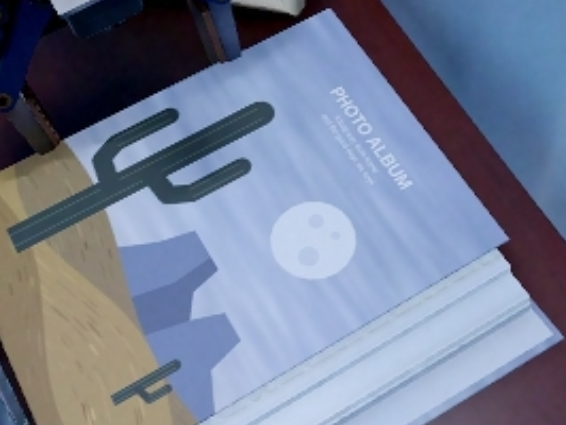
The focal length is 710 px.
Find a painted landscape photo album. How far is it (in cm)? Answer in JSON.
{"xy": [205, 256], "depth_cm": 26.4}
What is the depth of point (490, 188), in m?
0.298
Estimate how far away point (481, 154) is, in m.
0.307
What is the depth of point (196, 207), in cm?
27.3
